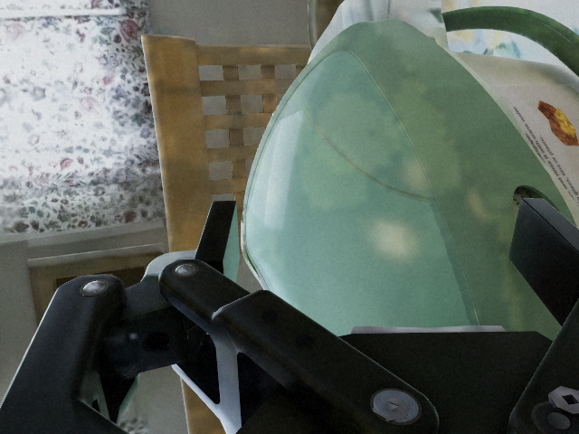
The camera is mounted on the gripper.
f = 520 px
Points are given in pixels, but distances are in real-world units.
* **line length point (482, 1) to point (416, 399):** 45.4 cm
* **farther from viewpoint point (482, 1) vs point (469, 422):** Point (482, 1)
* **distance point (469, 422) to point (229, 268):** 7.3 cm
* **estimated depth of point (416, 399):** 7.5 cm
* **point (576, 7) z-depth:** 37.0 cm
* **3D dist point (193, 117) to point (130, 345):** 84.9 cm
* **lens-to-point (229, 268) distance:** 13.5 cm
* **depth of point (130, 345):** 11.1 cm
